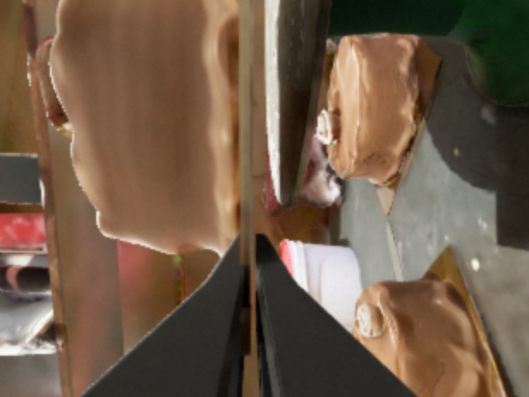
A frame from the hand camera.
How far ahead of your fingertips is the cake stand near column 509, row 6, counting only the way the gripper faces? roughly 159 mm
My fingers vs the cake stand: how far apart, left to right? 150 mm to the right
